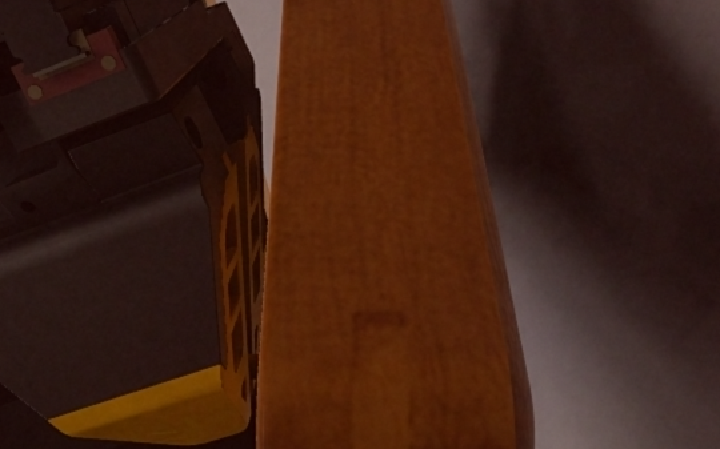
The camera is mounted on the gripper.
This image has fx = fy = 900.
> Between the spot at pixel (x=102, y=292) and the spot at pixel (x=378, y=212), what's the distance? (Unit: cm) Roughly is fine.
9 centimeters
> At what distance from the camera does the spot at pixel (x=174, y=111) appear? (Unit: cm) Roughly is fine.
15 centimeters
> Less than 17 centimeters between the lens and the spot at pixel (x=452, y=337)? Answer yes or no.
yes
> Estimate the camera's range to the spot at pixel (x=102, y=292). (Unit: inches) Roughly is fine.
6 inches
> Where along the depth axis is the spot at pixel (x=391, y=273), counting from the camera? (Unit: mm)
77 millimeters
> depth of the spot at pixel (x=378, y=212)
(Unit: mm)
82 millimeters
